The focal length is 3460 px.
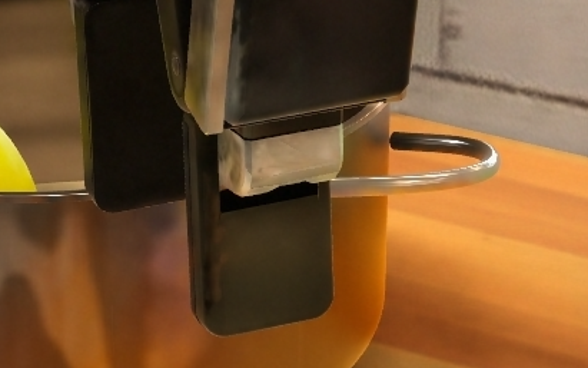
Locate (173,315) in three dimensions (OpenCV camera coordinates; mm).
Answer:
(-22, 24, 637)

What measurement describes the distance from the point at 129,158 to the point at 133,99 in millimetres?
10

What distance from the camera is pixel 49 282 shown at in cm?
62.9

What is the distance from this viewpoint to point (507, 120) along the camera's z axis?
2.658ft

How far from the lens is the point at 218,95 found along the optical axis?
0.494 m

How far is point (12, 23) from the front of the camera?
29.29 inches

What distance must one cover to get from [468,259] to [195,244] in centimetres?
21.8

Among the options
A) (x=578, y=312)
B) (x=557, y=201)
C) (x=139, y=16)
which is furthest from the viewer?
(x=557, y=201)

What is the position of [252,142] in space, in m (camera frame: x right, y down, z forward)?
(-0.006, -0.006, 0.513)

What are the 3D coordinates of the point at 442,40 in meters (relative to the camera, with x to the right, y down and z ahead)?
(0.035, -0.034, 0.814)

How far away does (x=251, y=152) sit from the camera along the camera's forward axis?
0.513 metres

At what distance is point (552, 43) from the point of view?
31.32 inches

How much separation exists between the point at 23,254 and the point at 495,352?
11.7cm

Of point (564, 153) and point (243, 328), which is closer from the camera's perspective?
point (243, 328)

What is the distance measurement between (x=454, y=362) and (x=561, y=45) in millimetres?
124

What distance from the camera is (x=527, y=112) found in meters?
0.806

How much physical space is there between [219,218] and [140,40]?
5.5cm

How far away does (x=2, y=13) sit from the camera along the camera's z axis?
0.743 metres

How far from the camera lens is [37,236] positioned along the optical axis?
2.053ft

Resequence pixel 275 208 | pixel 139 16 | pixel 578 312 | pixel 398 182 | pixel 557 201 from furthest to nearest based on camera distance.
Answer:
1. pixel 557 201
2. pixel 578 312
3. pixel 398 182
4. pixel 139 16
5. pixel 275 208

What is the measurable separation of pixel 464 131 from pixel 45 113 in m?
0.115

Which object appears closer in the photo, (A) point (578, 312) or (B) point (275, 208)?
(B) point (275, 208)

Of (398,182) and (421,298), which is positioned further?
(421,298)
